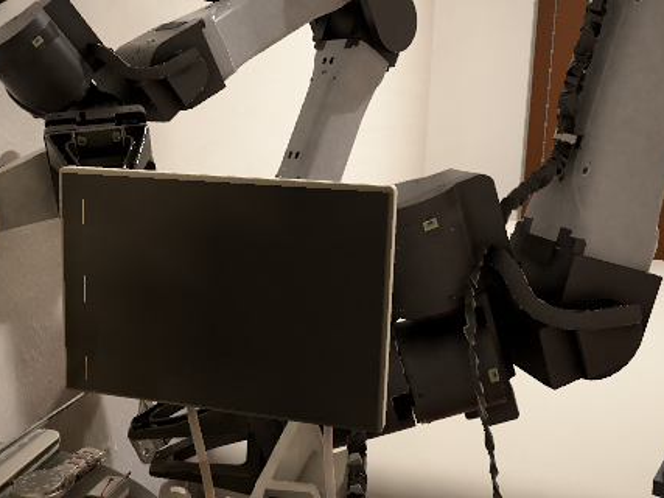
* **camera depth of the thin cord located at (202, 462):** 26 centimetres
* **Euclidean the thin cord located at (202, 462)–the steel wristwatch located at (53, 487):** 31 centimetres
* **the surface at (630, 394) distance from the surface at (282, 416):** 112 centimetres
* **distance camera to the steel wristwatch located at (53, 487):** 52 centimetres
